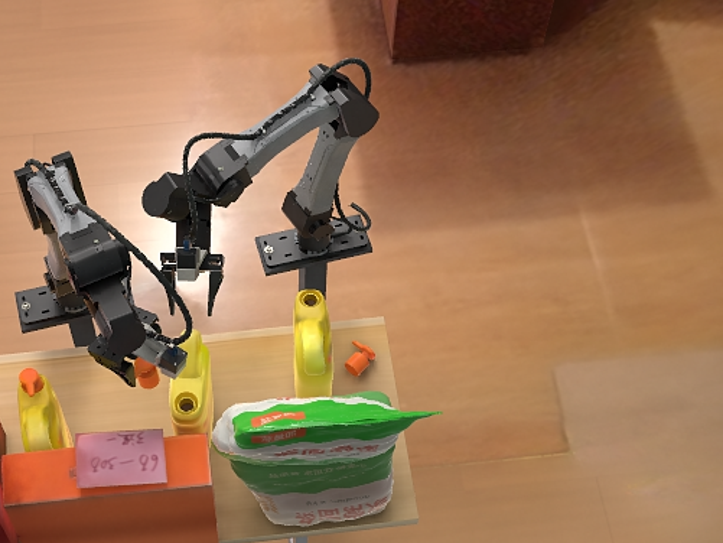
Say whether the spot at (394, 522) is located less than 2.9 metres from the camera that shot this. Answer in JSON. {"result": true}
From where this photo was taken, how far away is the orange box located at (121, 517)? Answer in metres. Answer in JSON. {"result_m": 1.97}
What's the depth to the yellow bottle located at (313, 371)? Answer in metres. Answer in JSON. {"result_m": 2.09}
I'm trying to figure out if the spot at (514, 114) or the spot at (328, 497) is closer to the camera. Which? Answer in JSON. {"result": "spot at (328, 497)"}
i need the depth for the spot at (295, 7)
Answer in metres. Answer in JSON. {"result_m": 3.72}
